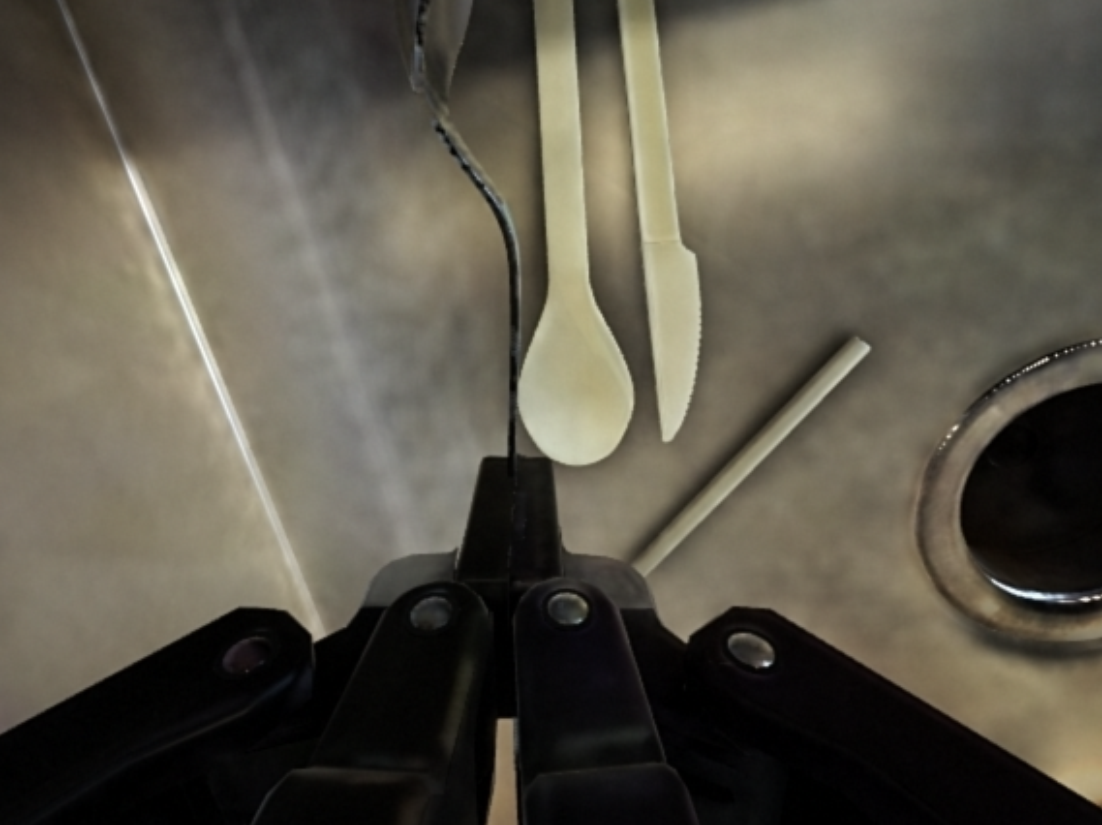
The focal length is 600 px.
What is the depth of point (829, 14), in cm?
16.1
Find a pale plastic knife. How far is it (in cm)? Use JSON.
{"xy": [671, 275], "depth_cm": 18.1}
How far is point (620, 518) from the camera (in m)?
0.210
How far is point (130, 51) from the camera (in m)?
0.169
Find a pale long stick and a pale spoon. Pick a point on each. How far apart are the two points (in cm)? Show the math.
Pale long stick: pixel (653, 558), depth ≈ 20.7 cm
Pale spoon: pixel (556, 397), depth ≈ 19.4 cm
Gap in the image plane ≈ 6.6 cm
Depth gap = 20.7 - 19.4 = 1.3 cm
Total distance = √(gap in the image plane² + depth gap²) = √(6.6² + 1.3²) = 6.7 cm
